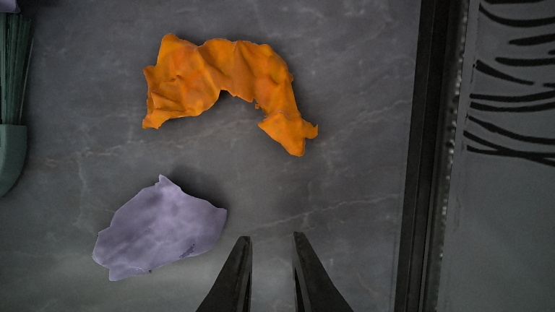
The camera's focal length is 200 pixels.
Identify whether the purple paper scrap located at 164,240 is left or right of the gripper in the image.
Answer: Left
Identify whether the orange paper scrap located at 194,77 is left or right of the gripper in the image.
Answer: Left
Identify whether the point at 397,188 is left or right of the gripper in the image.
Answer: Right
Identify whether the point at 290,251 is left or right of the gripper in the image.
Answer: Right
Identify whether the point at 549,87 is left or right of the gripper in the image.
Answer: Right
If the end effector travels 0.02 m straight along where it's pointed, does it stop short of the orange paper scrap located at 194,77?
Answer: Yes
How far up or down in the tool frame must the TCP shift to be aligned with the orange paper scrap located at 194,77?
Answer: Up: 0.069 m
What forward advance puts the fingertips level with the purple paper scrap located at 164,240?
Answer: 0.009 m
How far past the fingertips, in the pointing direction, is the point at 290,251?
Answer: 0.016 m
